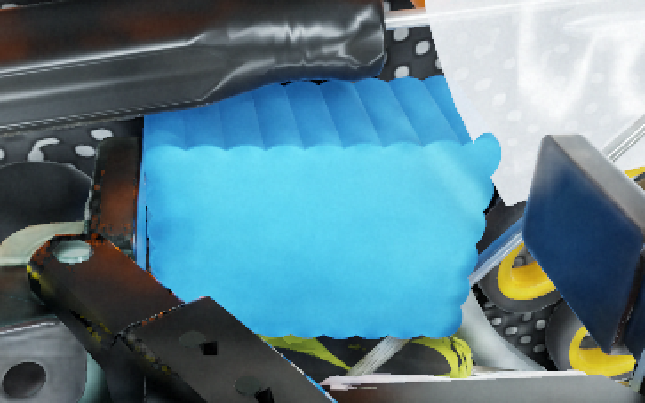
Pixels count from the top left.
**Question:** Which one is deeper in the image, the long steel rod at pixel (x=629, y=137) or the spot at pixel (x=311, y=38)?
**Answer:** long steel rod at pixel (x=629, y=137)

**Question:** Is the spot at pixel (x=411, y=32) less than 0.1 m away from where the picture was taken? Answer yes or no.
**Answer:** no

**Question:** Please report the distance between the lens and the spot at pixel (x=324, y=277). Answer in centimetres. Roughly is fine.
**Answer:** 17

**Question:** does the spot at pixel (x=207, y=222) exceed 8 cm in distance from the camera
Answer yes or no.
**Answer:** yes

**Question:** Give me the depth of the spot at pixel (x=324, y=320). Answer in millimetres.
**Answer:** 178

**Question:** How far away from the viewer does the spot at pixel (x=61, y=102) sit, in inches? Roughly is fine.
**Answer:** 6

